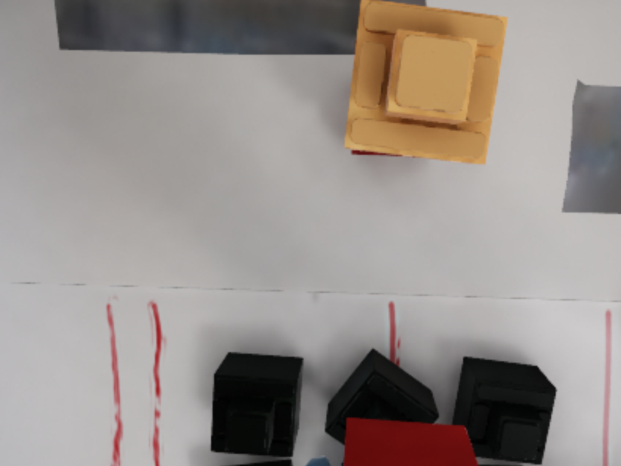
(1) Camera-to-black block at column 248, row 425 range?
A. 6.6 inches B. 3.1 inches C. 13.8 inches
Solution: A. 6.6 inches
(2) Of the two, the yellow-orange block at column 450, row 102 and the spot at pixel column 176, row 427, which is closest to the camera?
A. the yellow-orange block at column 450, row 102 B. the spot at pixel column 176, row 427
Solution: A. the yellow-orange block at column 450, row 102
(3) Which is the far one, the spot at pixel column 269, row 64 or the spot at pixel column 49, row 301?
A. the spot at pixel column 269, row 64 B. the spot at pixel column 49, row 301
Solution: B. the spot at pixel column 49, row 301
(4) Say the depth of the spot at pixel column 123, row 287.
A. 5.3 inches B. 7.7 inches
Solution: B. 7.7 inches
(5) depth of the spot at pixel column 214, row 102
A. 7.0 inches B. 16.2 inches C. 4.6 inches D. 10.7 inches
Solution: A. 7.0 inches
